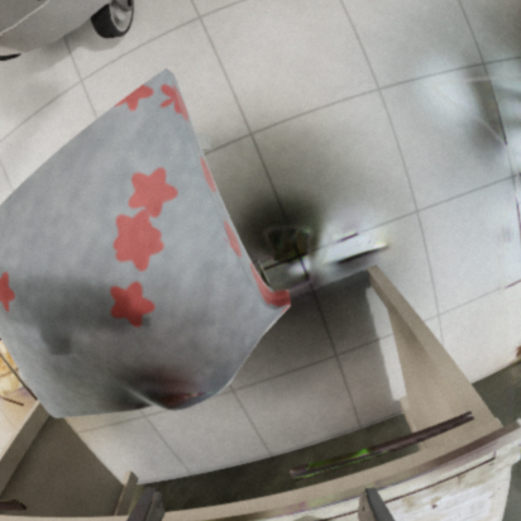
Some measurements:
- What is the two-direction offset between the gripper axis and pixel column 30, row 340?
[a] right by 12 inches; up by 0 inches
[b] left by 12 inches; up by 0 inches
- b
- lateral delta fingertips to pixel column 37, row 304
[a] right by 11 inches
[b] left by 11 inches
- b
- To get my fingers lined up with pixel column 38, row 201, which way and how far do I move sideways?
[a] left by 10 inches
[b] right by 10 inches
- a
